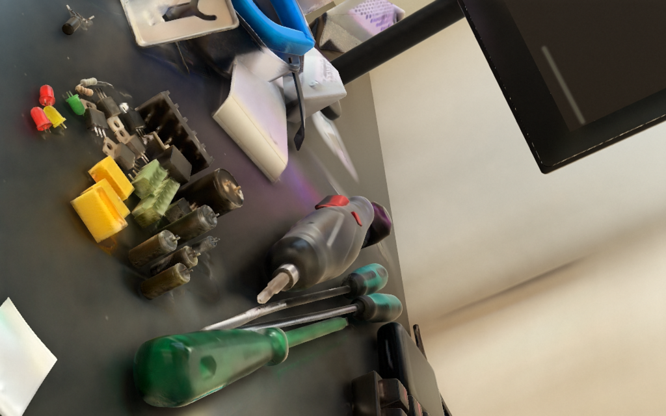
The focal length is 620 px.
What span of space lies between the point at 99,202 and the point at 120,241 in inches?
1.01

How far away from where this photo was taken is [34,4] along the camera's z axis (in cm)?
28.3

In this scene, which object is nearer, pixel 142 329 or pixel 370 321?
pixel 142 329

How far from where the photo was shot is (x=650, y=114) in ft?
1.113

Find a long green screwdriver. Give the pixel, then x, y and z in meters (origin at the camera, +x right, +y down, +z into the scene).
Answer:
[202,358], at (-0.049, 0.056, 0.231)

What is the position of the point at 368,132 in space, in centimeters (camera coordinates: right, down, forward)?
(5.2, -10.9, 90.0)

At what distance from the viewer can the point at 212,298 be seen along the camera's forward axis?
30.5cm

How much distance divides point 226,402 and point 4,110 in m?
0.151

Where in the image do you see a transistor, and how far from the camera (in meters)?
[100, 125], 0.277 meters

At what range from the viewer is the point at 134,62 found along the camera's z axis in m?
0.345

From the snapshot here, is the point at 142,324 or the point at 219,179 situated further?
the point at 219,179

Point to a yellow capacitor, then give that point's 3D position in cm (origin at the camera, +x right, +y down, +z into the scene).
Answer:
(99, 225), at (-9.2, 0.7, 24.3)

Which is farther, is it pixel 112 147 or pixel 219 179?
pixel 219 179

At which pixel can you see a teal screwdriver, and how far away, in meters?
(373, 312), 0.463 meters

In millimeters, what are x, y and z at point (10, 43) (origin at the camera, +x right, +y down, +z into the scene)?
(-133, -67, 254)

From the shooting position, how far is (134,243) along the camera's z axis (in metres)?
0.269

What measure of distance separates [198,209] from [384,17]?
562mm

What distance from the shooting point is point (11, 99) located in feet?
0.785

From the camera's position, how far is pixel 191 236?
11.04 inches

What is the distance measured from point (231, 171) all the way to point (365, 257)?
0.222 metres

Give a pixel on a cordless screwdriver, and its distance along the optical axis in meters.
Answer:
[343,233], 0.396 meters

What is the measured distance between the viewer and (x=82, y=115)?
277mm
